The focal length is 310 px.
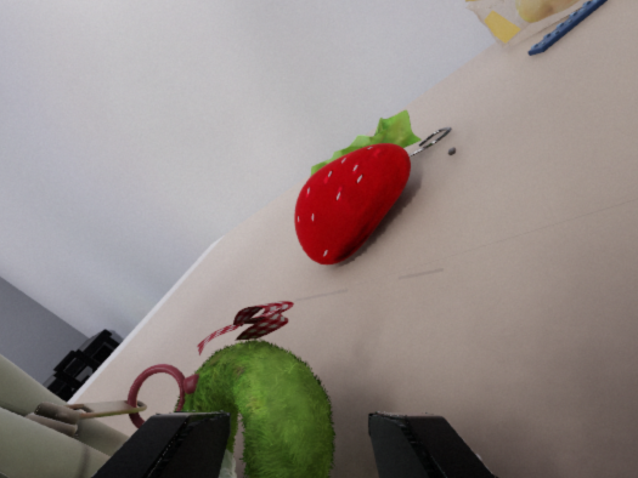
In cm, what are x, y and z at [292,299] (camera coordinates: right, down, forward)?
(-2.1, 4.6, 23.3)

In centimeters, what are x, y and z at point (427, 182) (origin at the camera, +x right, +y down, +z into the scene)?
(7.7, -3.9, 23.0)

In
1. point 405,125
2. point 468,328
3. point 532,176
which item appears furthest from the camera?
point 405,125

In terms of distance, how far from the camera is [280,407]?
74 millimetres

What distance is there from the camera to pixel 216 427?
0.066 m

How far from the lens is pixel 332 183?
8.49 inches

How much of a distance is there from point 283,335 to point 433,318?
0.104 metres

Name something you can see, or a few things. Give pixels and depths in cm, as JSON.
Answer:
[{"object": "red strawberry plush keychain", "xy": [322, 216], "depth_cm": 21.1}, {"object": "small blue block", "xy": [585, 13], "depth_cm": 26.2}]

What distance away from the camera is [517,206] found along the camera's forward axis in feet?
0.480

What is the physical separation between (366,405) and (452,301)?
0.054 metres

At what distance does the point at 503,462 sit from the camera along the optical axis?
77 mm

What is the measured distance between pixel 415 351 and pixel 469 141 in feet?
0.577

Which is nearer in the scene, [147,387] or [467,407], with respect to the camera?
[467,407]

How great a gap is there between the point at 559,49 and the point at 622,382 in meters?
0.274

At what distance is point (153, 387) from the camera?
0.960 feet

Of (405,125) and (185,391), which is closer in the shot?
(185,391)

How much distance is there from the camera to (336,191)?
8.31 inches

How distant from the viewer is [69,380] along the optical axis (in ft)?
3.655
